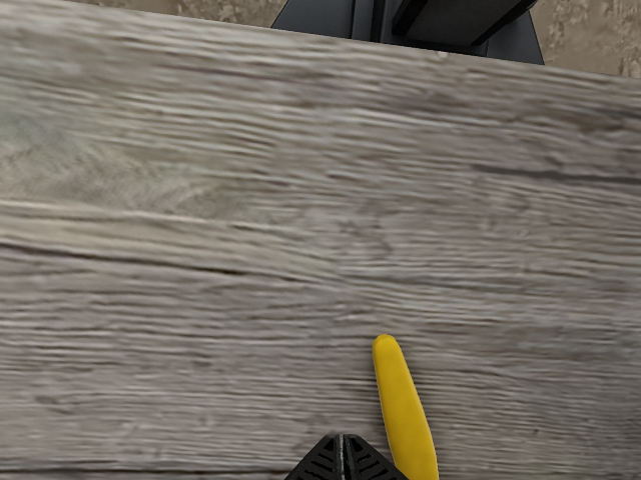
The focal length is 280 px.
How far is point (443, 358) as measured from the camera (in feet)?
0.419

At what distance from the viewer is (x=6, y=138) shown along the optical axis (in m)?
0.099

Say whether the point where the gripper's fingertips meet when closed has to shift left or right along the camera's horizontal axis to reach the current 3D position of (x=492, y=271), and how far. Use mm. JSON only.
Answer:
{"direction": "right", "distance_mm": 69}

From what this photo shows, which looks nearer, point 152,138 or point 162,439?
point 152,138

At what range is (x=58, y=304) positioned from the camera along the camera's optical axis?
4.41 inches

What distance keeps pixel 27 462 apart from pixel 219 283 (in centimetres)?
12.3

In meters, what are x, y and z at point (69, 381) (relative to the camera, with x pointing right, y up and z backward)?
(-0.108, -0.061, -0.118)

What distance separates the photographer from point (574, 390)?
0.445 feet

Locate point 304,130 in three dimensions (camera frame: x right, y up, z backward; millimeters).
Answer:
(-6, 42, -105)

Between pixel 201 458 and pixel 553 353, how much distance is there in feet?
0.568

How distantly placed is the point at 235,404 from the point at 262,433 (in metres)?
0.020

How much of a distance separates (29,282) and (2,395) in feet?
0.178

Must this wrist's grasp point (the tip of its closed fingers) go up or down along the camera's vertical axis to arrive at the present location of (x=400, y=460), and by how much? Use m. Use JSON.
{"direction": "down", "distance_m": 0.035}

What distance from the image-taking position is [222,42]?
98 millimetres

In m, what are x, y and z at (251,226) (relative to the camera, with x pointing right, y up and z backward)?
(-0.028, 0.005, -0.111)

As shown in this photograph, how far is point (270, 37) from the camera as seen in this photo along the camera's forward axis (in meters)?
0.098

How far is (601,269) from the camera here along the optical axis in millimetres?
124

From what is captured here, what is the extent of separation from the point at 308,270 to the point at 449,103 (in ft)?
0.281

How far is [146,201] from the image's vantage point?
0.349 feet

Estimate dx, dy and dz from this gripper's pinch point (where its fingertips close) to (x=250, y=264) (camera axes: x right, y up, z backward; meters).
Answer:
(-0.035, 0.055, -0.025)

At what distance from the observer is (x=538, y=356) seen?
13.1 centimetres

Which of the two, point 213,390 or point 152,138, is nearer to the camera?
point 152,138

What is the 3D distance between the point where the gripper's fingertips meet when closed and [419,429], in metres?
0.054

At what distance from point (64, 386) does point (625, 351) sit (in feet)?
0.846

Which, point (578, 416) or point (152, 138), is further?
point (578, 416)
